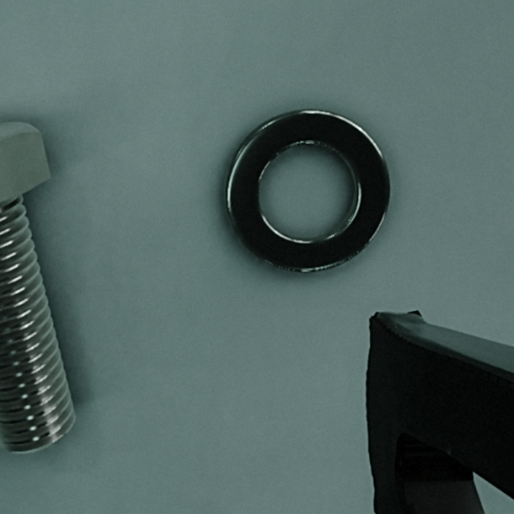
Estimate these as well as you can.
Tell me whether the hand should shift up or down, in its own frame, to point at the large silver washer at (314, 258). down
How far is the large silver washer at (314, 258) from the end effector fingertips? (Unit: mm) around 84 millimetres
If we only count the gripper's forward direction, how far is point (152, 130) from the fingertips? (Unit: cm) around 8.2 centimetres
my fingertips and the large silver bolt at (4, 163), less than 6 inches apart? yes
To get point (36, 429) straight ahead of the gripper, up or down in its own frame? down
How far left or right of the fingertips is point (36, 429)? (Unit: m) 0.027 metres left
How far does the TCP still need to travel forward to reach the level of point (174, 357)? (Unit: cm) around 7.6 centimetres
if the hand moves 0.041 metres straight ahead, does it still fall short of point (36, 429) yes
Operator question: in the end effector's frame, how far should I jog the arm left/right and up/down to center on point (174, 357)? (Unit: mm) 1 millimetre right, 44 millimetres down
